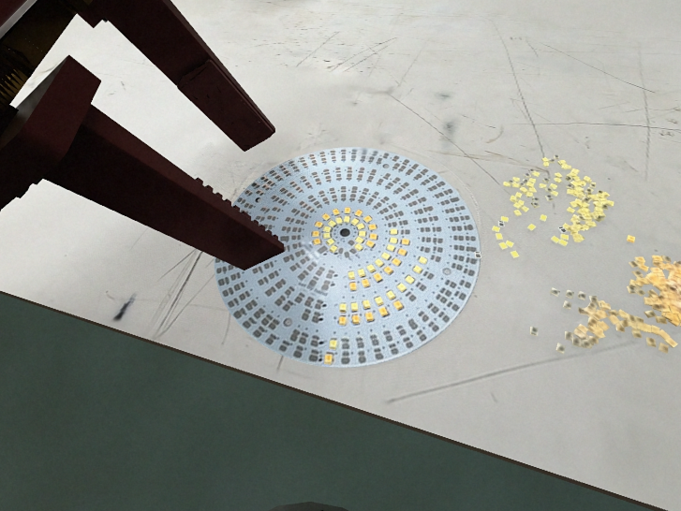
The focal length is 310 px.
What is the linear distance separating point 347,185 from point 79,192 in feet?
0.417

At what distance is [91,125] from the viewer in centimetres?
7.0

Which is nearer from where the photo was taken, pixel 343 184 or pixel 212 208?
pixel 212 208

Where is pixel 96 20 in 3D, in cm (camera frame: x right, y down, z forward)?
(-9.3, -9.0, 12.0)

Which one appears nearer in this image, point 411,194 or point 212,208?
point 212,208

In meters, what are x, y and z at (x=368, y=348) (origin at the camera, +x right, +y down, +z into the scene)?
(0.012, 0.040, 0.130)

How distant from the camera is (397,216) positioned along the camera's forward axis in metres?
0.168

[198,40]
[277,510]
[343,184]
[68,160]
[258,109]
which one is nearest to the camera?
[68,160]

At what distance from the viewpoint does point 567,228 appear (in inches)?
6.18

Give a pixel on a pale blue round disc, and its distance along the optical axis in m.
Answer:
(360, 291), 0.145 m

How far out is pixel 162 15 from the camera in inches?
4.81

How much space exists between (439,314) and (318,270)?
0.061 m

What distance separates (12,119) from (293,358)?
10.8cm

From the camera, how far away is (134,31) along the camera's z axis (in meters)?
0.125

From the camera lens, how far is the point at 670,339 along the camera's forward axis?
124 millimetres

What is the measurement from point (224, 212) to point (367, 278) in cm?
7.4

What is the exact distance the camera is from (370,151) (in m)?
0.199

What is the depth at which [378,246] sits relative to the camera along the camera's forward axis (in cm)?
15.8
